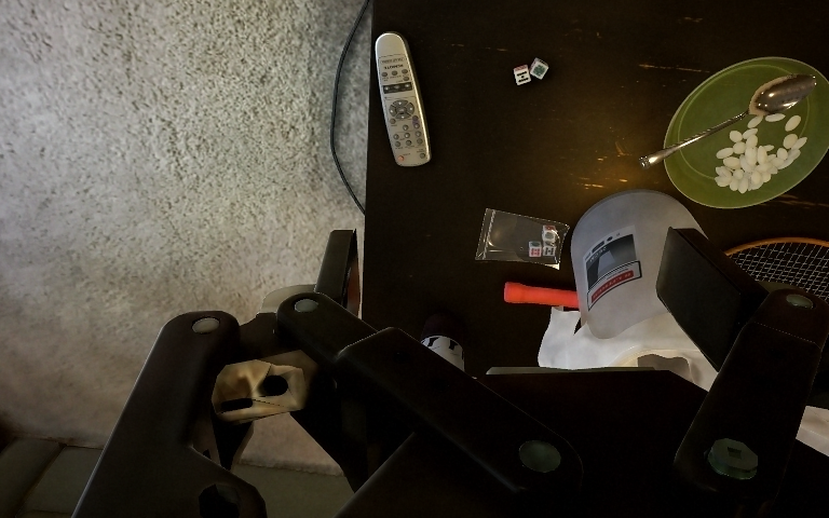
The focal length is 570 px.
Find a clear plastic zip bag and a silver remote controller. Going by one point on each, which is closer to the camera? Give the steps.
Clear plastic zip bag: at (538, 242), depth ~ 77.6 cm
Silver remote controller: at (396, 96), depth ~ 67.8 cm
Compare the depths: 67.8 < 77.6
Closer: silver remote controller
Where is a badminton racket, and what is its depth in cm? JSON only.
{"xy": [538, 294], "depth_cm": 81.1}
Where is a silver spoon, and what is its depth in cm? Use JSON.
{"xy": [772, 104], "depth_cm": 65.7}
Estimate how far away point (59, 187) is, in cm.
129.5
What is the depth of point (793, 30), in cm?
61.7
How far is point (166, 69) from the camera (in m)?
1.12
